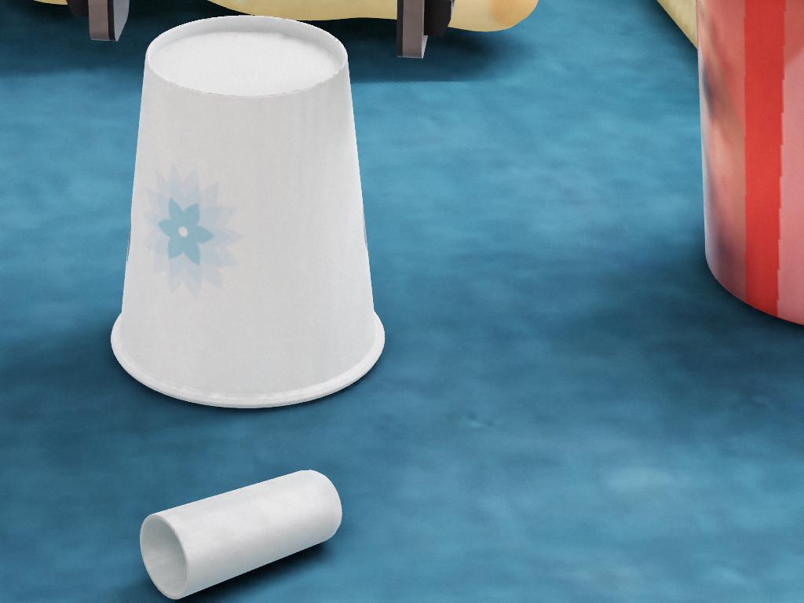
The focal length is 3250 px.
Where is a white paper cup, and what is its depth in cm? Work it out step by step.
Location: (247, 260)
Edge pixels: (239, 408), (286, 18)
Apparent size = sqrt((286 - 239)**2 + (408 - 18)**2) = 393 px
True size ~ 10.6 cm
Distance from the camera = focal length * true size / apparent size = 3250 * 10.6 / 393 = 87.7 cm
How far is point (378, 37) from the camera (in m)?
1.081
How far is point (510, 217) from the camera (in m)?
0.966
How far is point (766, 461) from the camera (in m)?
0.845
